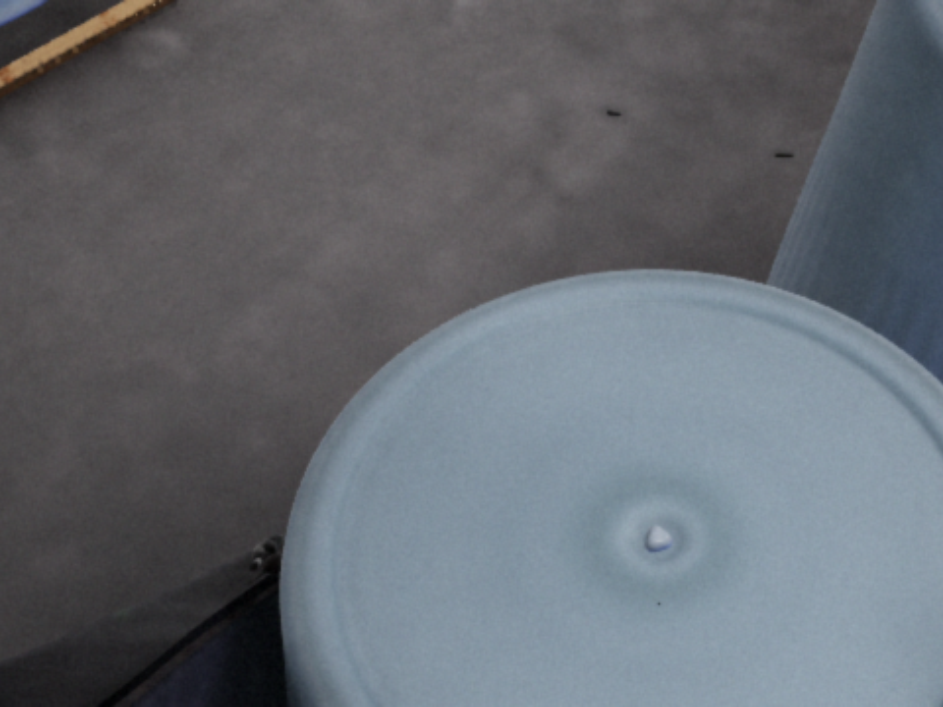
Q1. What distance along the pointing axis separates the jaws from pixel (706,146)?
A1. Approximately 0.191 m.

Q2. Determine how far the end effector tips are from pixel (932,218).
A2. Approximately 0.058 m.

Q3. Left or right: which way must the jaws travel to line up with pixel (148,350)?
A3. Left.

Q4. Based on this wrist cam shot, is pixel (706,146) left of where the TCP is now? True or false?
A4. False.

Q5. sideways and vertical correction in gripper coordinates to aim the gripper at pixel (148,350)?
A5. Left by 0.090 m and down by 0.020 m.

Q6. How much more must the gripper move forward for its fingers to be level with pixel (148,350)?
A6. Approximately 0.141 m.

